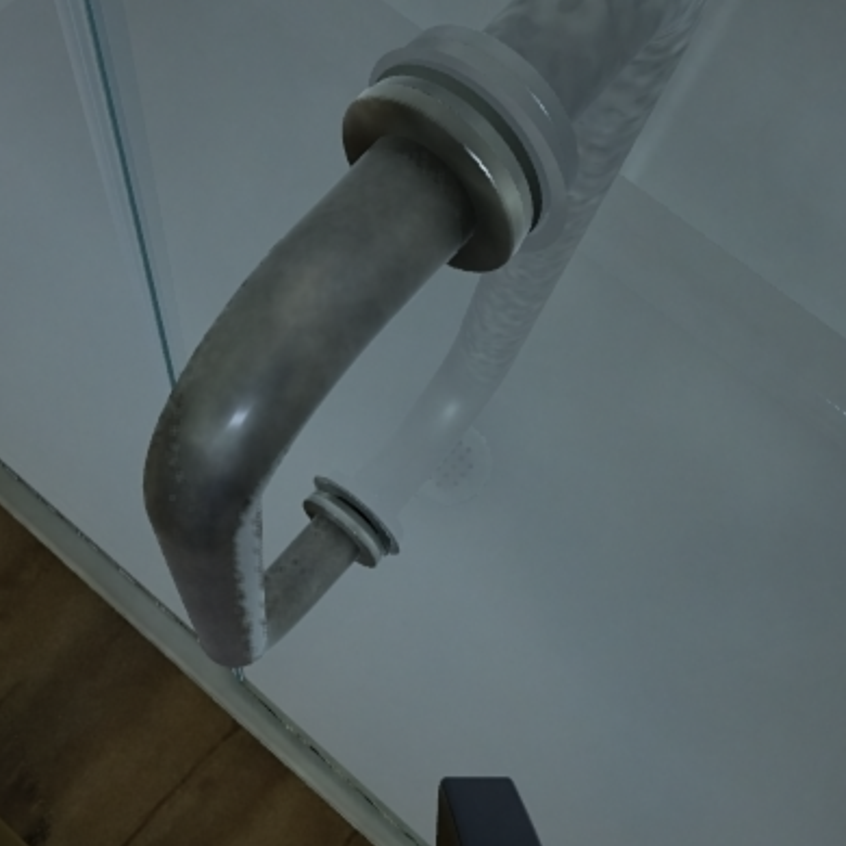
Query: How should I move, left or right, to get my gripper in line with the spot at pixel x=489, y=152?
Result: right
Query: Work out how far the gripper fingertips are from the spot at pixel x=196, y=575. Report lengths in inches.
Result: 3.1 in
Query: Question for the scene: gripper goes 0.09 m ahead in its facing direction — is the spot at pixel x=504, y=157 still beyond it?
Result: no
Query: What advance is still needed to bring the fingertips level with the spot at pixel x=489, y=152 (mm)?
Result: 45 mm
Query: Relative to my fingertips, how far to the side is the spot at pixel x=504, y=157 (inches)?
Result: right: 1.8 in
